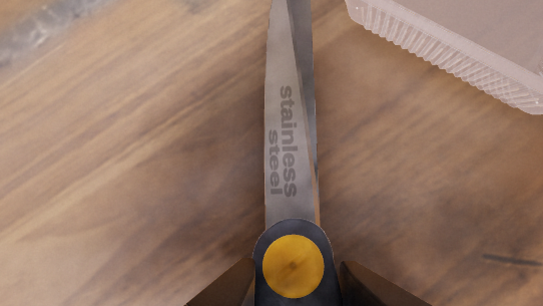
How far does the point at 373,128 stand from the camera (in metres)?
0.155

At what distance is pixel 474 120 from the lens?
155mm

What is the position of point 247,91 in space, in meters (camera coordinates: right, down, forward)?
(-0.010, -0.026, 0.160)

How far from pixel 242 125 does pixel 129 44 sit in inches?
2.53

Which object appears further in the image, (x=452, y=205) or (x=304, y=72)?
(x=452, y=205)

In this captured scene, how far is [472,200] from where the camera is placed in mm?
148

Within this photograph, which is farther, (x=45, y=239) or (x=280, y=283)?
(x=45, y=239)

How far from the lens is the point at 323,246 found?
0.102m

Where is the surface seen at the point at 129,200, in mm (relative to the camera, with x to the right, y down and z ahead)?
(-58, 19, 150)

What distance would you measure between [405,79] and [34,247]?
0.166m

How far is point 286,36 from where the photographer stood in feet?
0.396

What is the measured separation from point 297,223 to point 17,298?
4.70 inches

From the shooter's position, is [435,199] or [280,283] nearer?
[280,283]

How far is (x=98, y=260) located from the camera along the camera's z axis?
14.5 cm

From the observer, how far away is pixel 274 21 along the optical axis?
122 mm

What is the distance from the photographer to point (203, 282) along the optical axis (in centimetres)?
14.3
